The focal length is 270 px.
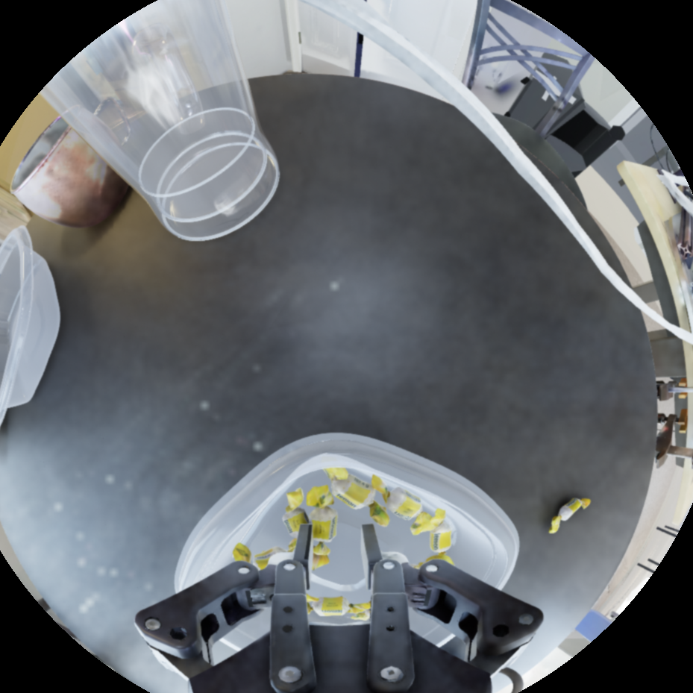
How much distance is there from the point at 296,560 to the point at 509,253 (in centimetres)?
23.2

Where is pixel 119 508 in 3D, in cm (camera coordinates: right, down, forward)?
(-18.3, 13.3, 13.4)

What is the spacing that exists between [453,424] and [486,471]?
0.05 metres

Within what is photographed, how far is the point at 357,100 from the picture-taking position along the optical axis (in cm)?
18.0

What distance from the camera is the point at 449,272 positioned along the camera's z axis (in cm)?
16.4

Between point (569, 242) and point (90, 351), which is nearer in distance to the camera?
point (90, 351)

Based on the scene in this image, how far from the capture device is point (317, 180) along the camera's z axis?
0.548ft

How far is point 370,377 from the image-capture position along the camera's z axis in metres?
0.15

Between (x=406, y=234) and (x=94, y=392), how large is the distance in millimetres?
264

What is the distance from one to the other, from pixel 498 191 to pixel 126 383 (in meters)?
0.33

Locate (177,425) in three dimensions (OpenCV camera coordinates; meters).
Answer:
(-0.109, 0.052, 0.146)

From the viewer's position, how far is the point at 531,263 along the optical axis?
169 millimetres

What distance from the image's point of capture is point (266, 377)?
152 millimetres

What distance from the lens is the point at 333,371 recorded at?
154 millimetres

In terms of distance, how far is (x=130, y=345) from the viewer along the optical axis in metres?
0.15

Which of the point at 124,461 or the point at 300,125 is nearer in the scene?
the point at 124,461
